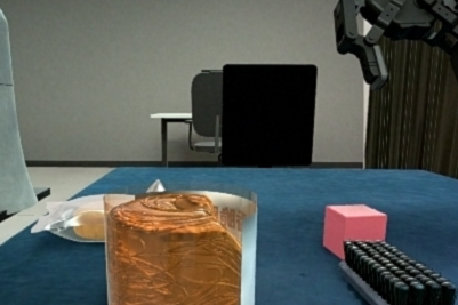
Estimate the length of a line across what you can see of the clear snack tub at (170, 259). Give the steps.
Actual size ≈ 7.5 cm
Edge pixels: (106, 270), (255, 270)
Apparent size = 255 - 106 = 149 px
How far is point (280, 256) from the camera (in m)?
0.337
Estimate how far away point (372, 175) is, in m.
0.731
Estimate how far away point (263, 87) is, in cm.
171.8
